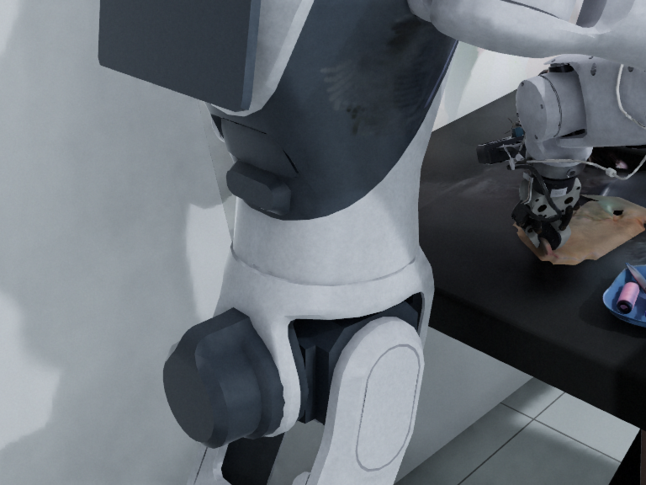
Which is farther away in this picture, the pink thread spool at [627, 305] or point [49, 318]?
point [49, 318]
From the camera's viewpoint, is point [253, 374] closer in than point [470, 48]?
yep
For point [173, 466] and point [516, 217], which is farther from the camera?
point [173, 466]
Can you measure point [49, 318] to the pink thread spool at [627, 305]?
80.6 cm
